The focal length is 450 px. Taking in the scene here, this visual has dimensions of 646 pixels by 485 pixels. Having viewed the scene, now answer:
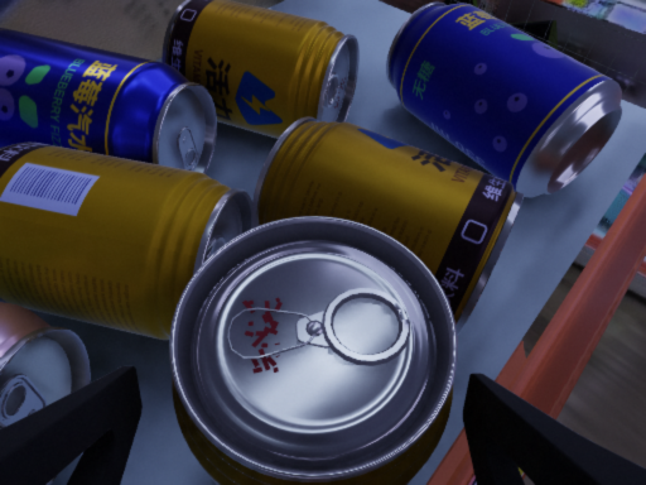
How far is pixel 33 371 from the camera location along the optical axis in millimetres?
139

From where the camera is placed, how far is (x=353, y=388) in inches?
3.51

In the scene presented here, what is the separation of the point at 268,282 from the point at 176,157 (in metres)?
0.138

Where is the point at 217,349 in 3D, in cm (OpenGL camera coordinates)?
(-2.2, -2.2, -9.3)

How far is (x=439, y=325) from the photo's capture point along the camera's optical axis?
98 mm

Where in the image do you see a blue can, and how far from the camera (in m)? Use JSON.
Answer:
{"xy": [434, 59], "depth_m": 0.236}

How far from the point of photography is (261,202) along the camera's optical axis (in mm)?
180

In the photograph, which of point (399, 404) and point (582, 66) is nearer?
point (399, 404)

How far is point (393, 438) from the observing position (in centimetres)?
8.6

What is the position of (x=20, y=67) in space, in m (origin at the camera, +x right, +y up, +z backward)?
(-0.133, 0.077, -0.199)

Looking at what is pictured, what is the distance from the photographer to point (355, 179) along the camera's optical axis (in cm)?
16.3

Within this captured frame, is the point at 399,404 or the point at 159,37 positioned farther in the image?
the point at 159,37

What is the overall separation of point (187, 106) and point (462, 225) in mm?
142

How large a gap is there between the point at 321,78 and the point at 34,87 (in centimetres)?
12.7

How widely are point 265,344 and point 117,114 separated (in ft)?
0.465

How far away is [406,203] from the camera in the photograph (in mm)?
156

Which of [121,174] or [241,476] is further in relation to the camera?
[121,174]

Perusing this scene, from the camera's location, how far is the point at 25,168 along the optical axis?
0.157 m
